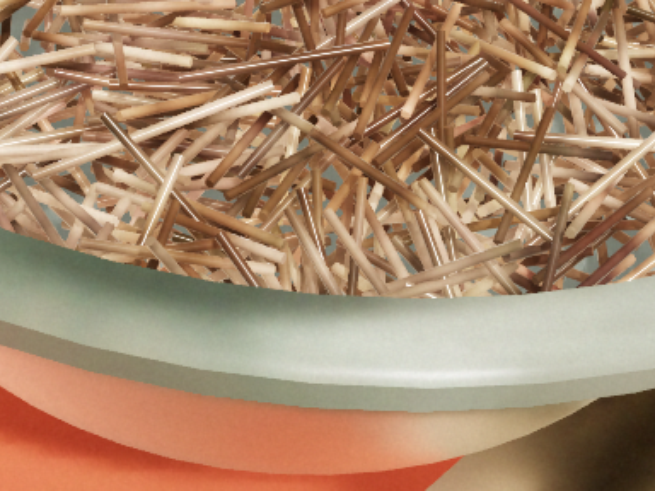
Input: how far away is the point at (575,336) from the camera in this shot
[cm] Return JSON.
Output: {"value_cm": 22.9}
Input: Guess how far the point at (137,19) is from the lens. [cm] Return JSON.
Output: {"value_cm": 38.6}
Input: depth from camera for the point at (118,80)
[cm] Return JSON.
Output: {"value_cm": 36.3}
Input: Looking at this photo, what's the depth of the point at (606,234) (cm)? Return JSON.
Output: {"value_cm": 36.8}
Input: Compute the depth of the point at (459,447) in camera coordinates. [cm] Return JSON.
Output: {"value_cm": 33.2}
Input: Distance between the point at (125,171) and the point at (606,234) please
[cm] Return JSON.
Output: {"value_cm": 10.7}
